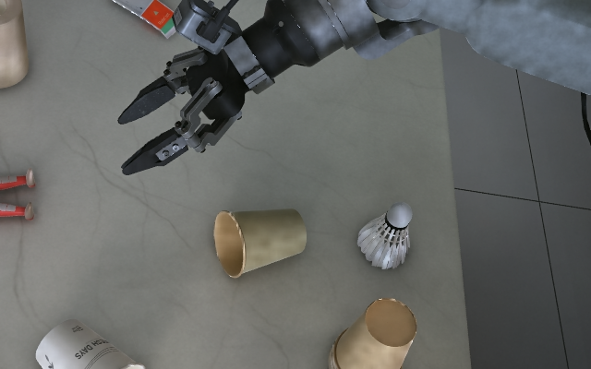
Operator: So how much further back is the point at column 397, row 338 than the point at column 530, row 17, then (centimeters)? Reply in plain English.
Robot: I'd say 10.7 cm.
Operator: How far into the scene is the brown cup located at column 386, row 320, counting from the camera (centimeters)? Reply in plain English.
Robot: Approximately 74.6 cm.
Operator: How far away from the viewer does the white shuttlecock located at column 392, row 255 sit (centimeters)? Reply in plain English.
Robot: 89.1 cm, roughly.
